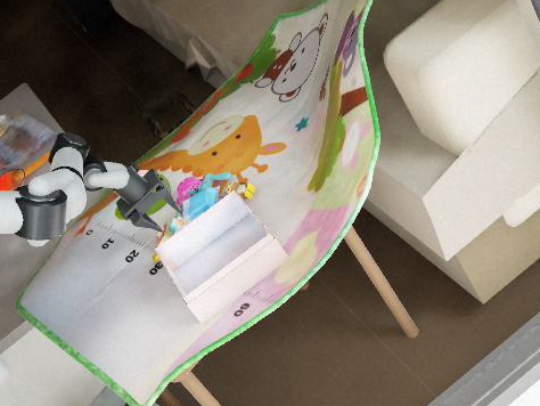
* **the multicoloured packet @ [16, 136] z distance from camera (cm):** 310
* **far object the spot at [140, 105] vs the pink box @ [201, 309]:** spot at [140, 105]
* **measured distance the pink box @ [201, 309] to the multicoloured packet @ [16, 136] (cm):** 156
